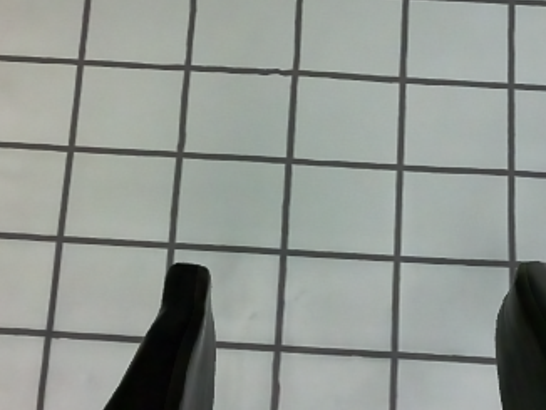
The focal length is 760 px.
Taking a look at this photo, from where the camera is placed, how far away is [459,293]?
0.312 m

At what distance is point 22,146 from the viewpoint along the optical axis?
0.329 meters

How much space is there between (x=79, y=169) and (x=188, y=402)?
239 millimetres

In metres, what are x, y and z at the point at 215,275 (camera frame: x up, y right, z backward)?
(-0.029, -0.024, -0.317)

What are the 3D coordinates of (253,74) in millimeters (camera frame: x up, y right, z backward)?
(57, -8, -330)

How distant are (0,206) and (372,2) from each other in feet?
0.605

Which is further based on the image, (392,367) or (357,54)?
(357,54)

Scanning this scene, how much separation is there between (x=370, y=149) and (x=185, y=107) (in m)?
0.083

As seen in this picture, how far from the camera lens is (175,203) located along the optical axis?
1.057ft

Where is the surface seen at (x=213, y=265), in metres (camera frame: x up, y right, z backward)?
(-0.025, -0.025, -0.318)

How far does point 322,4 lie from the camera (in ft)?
1.095

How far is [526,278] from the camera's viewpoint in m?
0.111

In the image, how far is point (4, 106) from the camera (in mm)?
332

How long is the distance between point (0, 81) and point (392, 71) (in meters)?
0.172

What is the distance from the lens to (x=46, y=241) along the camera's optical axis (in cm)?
32.2

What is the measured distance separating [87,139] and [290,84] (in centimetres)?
9.1

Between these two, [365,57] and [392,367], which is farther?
[365,57]

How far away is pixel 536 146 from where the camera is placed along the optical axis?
0.321m

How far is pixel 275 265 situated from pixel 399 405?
7.5 centimetres

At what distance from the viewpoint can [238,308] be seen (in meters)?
0.315
